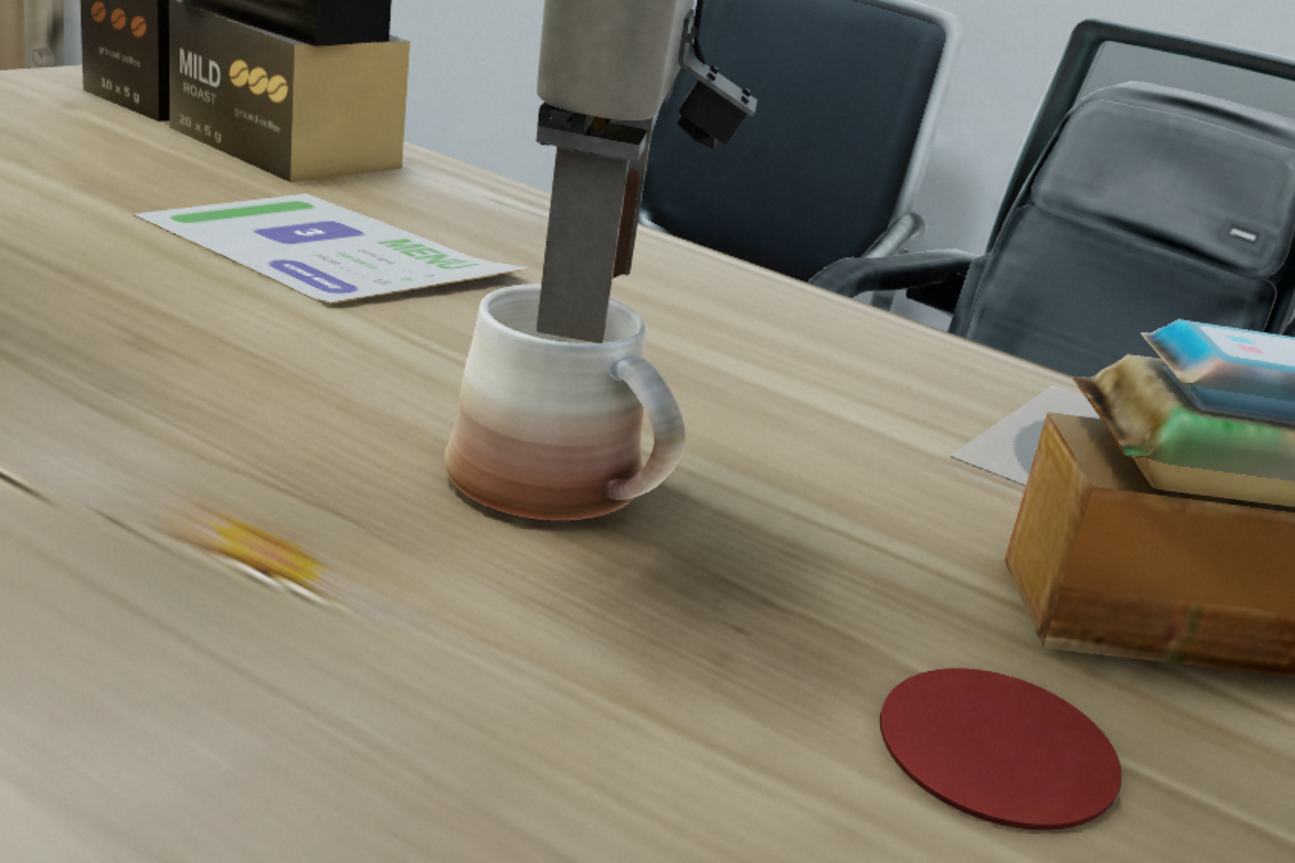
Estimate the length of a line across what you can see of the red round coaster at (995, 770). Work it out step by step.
Real size ≈ 9.1 cm
Edges: (881, 709), (1119, 788)
Size in the image = √((1119 - 881)² + (788 - 709)²) = 251 px
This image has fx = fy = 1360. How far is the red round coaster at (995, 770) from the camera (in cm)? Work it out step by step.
Depth = focal length · real size / size in the image = 1360 · 9.1 / 251 = 49.3 cm
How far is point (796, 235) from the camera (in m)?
1.92
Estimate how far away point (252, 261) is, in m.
0.82
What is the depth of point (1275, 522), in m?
0.56
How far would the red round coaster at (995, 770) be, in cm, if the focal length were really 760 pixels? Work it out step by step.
Depth = focal length · real size / size in the image = 760 · 9.1 / 251 = 27.6 cm
